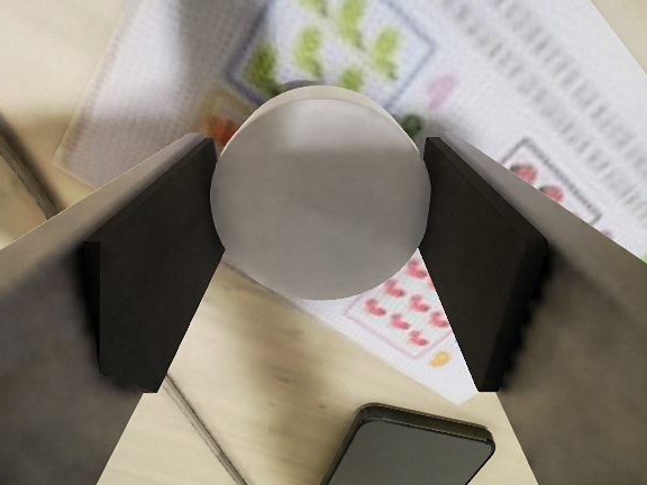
**Question:** The point at [407, 479] nearer to the lens than the point at [271, 91]?
**Answer:** nope

**Question:** how far is it the long thin cord seen at [6, 153] to the point at [407, 479]
**Answer:** 25.7 cm

**Question:** How much distance lies between the point at [619, 145] and the point at [526, 73], point to point?
**Answer:** 4.5 cm

**Question:** Compared with the point at [220, 276], is the point at [619, 145] closer to the camera?
**Answer:** yep

**Question:** camera to the long thin cord seen at [6, 153] distance pls
**Answer:** 13.2 cm

**Question:** is the camera less than 16 cm away from the point at [526, 73]
**Answer:** yep

**Question:** How far off is the point at [271, 91] from the point at [219, 126]?
**Answer:** 2.2 cm

**Question:** depth check: the point at [327, 431] vs the point at [219, 126], which is farther
**Answer:** the point at [327, 431]

